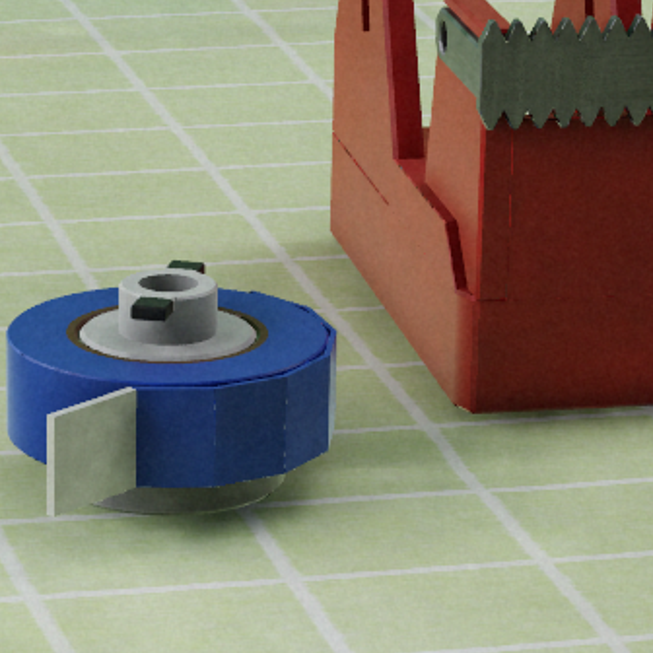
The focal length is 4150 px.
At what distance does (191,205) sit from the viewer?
0.993 metres

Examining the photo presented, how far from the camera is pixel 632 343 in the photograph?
0.850 m

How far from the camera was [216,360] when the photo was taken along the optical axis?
0.785m

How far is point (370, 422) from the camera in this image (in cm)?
84.4

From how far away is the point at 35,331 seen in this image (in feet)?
2.622

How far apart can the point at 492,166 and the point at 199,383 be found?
9.3 cm

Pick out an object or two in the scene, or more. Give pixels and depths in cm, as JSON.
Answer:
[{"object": "cutter", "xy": [580, 78], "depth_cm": 82.7}, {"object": "hub", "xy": [185, 296], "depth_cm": 79.0}, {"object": "roll", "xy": [65, 428], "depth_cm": 75.5}]

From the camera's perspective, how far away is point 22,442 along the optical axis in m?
0.791

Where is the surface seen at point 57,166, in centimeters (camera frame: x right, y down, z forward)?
(-6.6, -3.9, 102.3)

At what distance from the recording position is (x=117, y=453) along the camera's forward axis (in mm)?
768

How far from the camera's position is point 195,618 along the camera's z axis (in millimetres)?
740

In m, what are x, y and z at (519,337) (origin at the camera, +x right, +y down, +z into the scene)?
(0.039, 0.002, 0.845)

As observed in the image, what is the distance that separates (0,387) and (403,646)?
0.160 m
